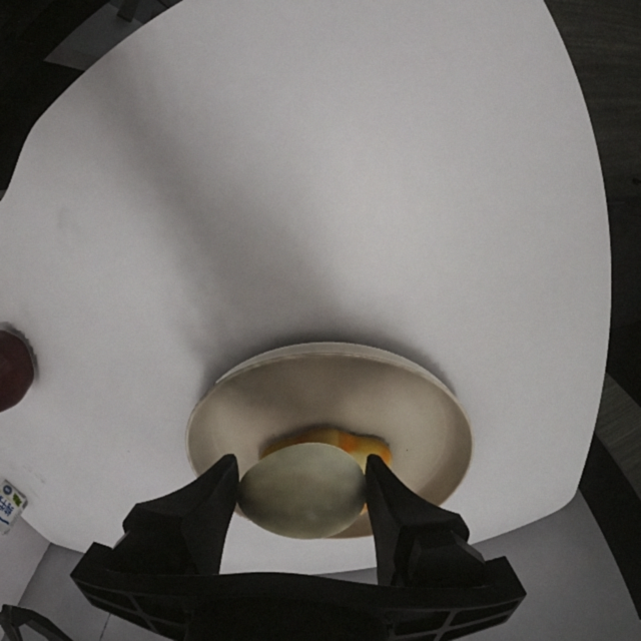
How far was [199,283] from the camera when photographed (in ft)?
0.621

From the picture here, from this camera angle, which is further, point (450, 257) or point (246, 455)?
point (246, 455)

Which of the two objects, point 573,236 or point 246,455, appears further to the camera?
point 246,455

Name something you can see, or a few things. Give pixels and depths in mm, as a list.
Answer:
- pale green egg (313,510): 116 mm

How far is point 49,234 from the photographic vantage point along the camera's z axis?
17.7 centimetres

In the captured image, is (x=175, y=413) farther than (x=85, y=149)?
Yes

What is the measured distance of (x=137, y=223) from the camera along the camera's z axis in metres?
0.174

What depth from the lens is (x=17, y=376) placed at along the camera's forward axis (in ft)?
0.656

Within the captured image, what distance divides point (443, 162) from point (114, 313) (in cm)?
23.5

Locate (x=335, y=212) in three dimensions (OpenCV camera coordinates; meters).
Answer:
(0.008, -0.058, 0.168)

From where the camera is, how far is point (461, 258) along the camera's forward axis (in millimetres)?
175

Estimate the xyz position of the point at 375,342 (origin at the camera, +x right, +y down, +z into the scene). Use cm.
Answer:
(3.4, 1.3, 20.1)

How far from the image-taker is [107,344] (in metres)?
0.213

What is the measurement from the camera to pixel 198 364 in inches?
8.46

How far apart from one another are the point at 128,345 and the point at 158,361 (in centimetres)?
2.7

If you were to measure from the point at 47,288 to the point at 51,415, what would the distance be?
0.165 meters

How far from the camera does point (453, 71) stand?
0.129 metres

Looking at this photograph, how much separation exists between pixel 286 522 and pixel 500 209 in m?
0.194
